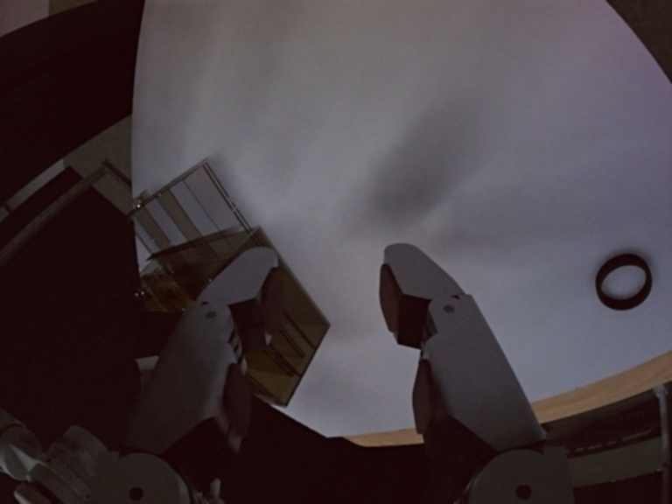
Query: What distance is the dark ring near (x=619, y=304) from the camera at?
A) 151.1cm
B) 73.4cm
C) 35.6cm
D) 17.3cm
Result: D
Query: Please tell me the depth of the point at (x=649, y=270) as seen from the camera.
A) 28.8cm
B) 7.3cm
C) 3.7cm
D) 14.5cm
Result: D
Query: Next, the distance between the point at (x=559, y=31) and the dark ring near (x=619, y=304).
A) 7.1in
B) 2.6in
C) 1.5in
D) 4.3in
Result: A
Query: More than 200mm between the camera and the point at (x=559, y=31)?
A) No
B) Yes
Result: A
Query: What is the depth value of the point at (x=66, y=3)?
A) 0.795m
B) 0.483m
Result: A
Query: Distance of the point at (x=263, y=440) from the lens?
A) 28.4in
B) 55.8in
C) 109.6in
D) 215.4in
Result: B
